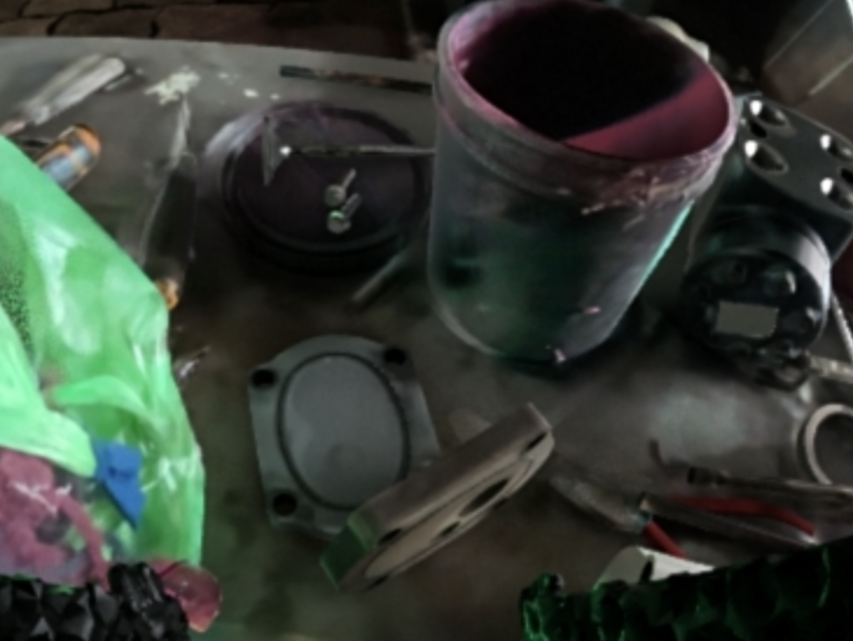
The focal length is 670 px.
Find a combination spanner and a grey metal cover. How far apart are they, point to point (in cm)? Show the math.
Combination spanner: pixel (802, 366), depth: about 32.0 cm
Grey metal cover: pixel (354, 443), depth: about 28.8 cm
Gap across the image: about 25.5 cm
Depth gap = 32.0 - 28.8 = 3.2 cm
Total distance = sqrt(gap across the image^2 + depth gap^2) = sqrt(25.5^2 + 3.2^2) = 25.7 cm
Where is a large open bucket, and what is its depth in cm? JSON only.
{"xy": [594, 176], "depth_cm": 22.5}
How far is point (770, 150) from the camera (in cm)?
30.9
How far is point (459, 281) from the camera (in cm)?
31.4
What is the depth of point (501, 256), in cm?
27.8
